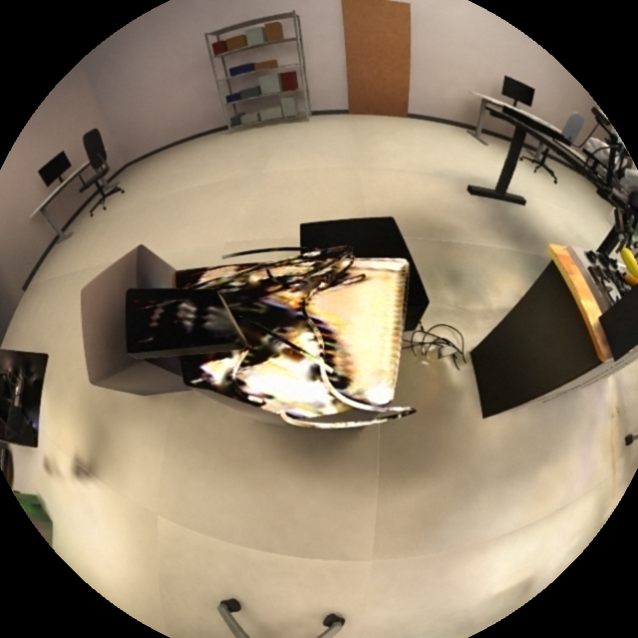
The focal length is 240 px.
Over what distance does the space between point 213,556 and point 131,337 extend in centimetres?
80.9

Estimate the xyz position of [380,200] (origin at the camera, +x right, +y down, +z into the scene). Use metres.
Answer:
(0.386, -0.744, 1.371)

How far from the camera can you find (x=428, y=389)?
2.551ft

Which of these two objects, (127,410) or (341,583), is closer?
(341,583)

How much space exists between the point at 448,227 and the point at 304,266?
1167mm

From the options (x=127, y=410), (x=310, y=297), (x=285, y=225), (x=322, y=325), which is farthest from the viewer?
(x=285, y=225)

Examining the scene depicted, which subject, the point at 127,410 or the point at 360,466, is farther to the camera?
the point at 127,410

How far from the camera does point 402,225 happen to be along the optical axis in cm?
122.9

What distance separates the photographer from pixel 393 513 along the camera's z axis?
0.57 m

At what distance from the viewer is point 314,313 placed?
1.324 feet

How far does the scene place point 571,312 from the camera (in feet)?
1.06

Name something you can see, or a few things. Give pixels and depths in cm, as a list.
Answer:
- flat black box (211, 323): 36.6 cm
- cable-covered box (346, 329): 38.3 cm

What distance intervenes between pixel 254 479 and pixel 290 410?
1.830ft

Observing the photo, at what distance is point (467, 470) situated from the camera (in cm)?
60.7

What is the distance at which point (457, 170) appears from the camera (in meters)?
1.64

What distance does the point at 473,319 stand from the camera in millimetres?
900

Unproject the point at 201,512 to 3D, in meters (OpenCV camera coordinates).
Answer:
(-0.415, 0.687, 0.594)

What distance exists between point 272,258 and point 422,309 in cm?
75.2
